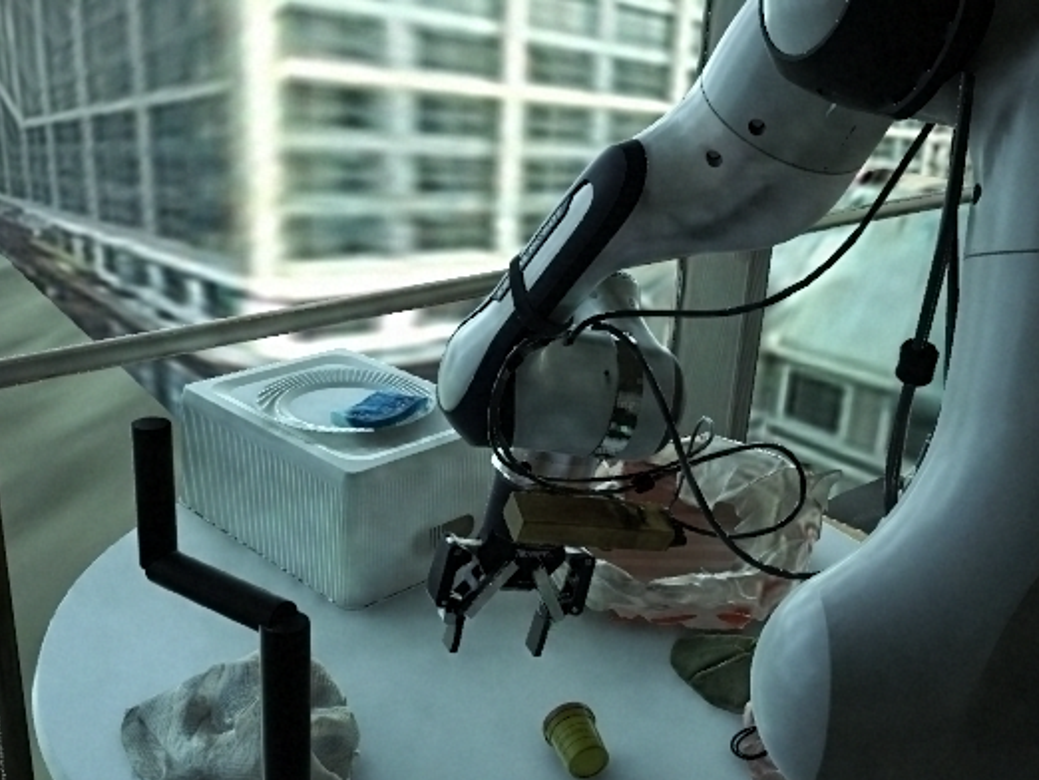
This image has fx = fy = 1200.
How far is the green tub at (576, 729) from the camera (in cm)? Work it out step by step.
Physical size ≈ 6.3 cm
Edges: (562, 712), (595, 777)
Size in the image = √((595 - 562)² + (777 - 712)²) = 73 px
Depth = focal length × physical size / size in the image = 1200 × 6.3 / 73 = 103.6 cm
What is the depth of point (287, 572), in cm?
141.5
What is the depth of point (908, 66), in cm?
51.5
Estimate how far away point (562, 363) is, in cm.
84.3
